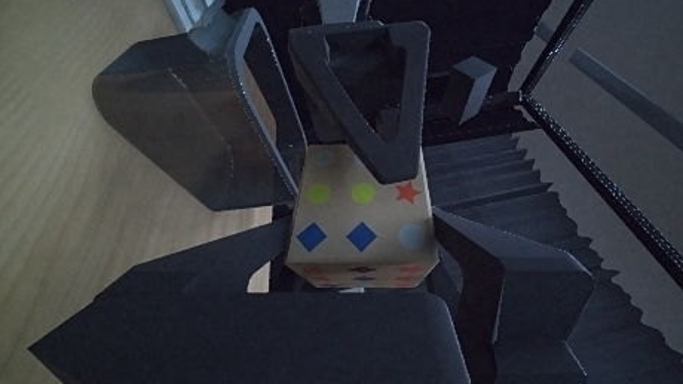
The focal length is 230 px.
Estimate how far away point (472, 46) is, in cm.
146.5
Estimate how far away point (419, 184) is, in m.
0.098
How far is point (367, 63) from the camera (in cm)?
10.7
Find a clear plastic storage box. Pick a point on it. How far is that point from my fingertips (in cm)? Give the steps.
Where the fingertips would meet: at (364, 215), depth ≈ 12.5 cm
Clear plastic storage box: at (205, 110), depth ≈ 20.0 cm
Forward = object depth - fingertip depth = 20.0 - 12.5 = 7.5 cm
Right of the fingertips ≈ -14.3 cm
Down from the fingertips ≈ -7.7 cm
Straight-line distance = sqrt(forward^2 + right^2 + down^2) = sqrt(7.5^2 + (-14.3)^2 + (-7.7)^2) = 17.9 cm
